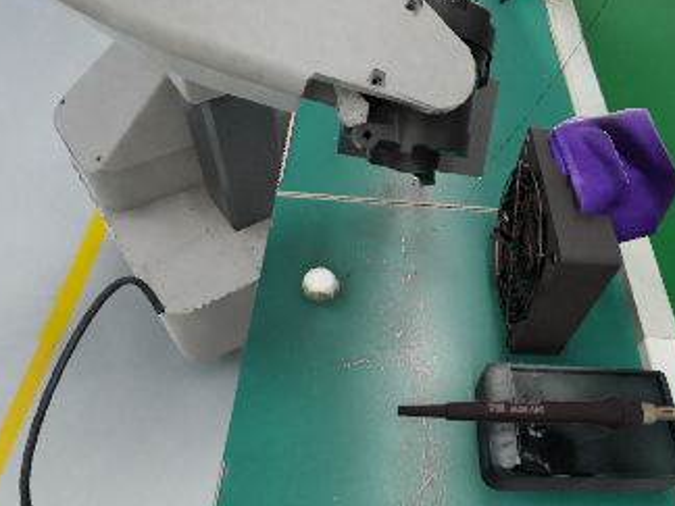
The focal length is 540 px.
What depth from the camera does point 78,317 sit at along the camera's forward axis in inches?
50.67

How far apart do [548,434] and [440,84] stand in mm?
228

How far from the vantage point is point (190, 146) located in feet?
3.65

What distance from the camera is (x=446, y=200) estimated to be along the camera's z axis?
482 millimetres

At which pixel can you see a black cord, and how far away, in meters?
[28, 459], 0.343 meters

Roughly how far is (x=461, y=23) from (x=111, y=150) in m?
0.94

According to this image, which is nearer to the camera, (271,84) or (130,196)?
(271,84)

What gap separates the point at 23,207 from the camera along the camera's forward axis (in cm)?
149.1

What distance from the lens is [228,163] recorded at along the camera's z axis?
98.4 centimetres

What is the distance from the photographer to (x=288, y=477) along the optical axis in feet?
1.10

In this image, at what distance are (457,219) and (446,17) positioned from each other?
0.878ft

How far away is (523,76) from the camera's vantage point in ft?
1.98

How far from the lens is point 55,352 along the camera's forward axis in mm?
1234

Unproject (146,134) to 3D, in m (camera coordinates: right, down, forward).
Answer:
(-0.329, -0.210, 1.068)

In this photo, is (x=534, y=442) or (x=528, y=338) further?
(x=528, y=338)

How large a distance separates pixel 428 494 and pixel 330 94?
24.4cm

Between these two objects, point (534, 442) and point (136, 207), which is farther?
point (136, 207)

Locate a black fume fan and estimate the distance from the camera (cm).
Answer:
(544, 232), 34.6 cm

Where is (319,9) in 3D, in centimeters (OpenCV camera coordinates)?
(-0.4, -8.6, 20.1)
